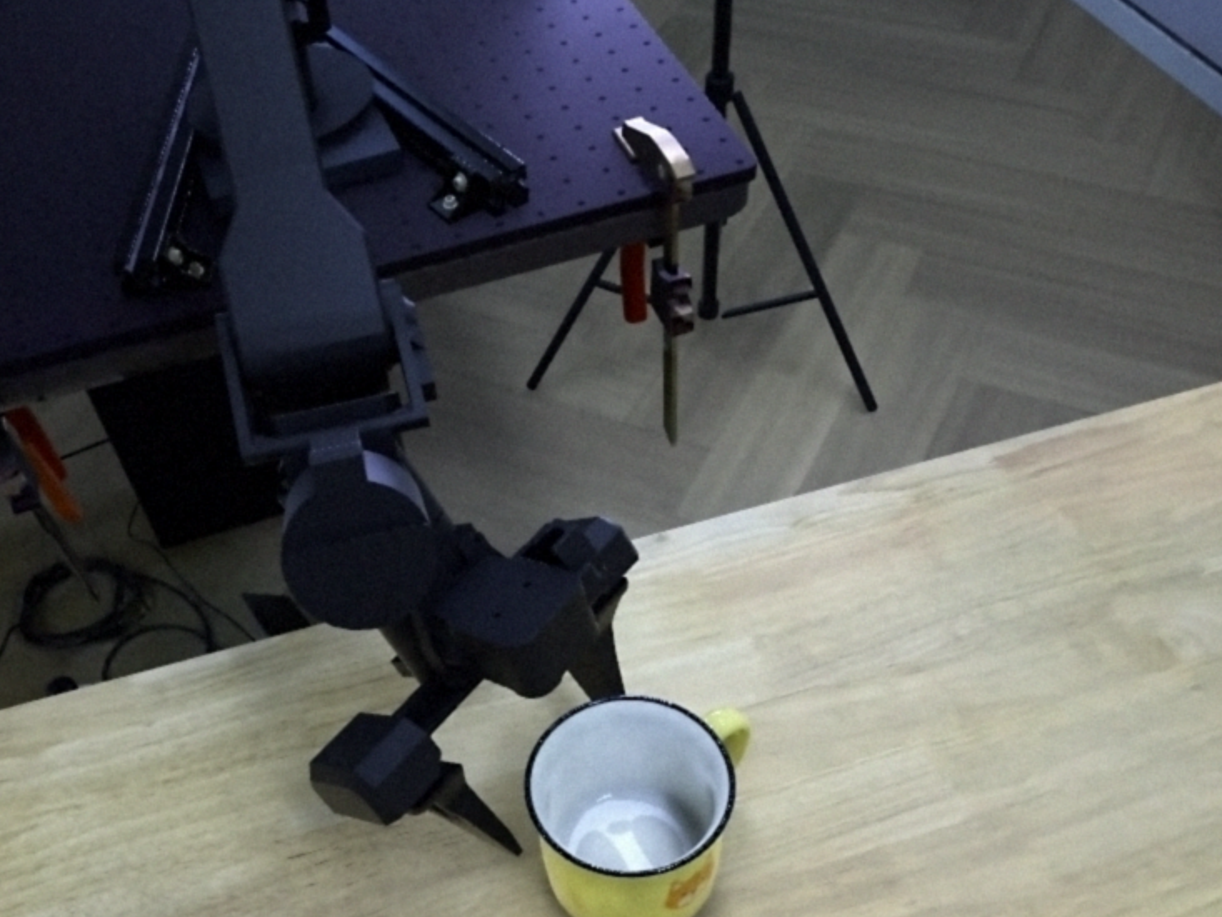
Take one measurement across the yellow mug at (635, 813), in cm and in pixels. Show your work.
Physical span ≈ 9.2 cm
Endpoints: (523, 787), (721, 834)
Apparent span = √((721 − 523)² + (834 − 787)²) = 204 px
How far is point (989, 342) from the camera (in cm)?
187.4
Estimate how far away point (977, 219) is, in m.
2.062
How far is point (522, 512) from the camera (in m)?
1.730
